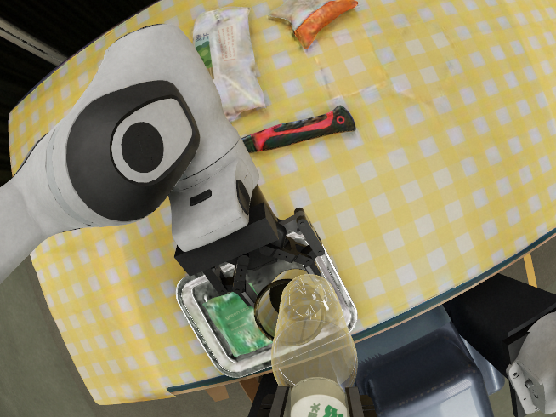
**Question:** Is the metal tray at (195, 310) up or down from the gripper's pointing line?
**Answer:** down

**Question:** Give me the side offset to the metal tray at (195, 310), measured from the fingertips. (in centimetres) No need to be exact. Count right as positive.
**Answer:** -20

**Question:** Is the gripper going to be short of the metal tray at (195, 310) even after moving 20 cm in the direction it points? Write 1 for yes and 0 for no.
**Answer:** 1

